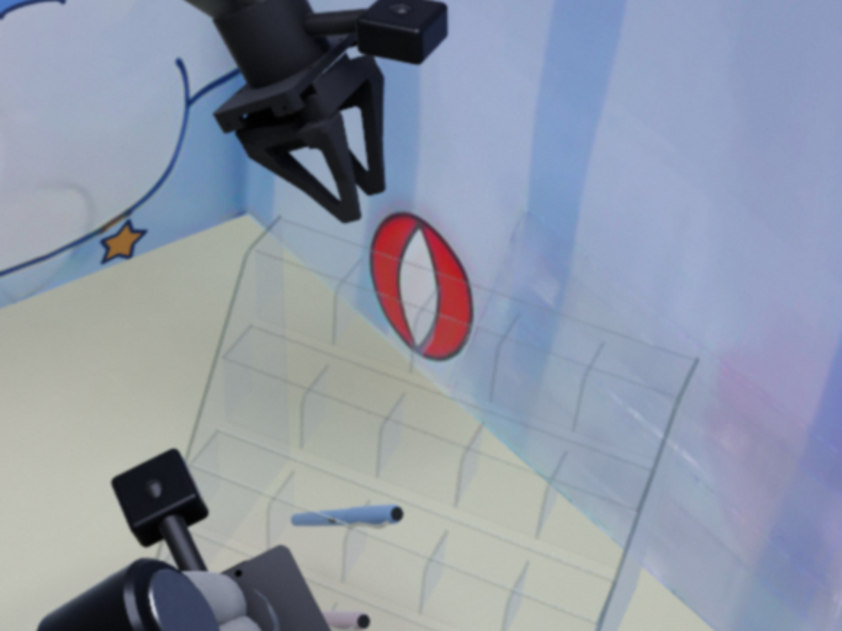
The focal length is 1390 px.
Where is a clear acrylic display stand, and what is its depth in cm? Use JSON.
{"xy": [475, 445], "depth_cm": 96.8}
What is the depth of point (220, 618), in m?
0.700
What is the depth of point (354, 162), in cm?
90.6
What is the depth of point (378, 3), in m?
0.803
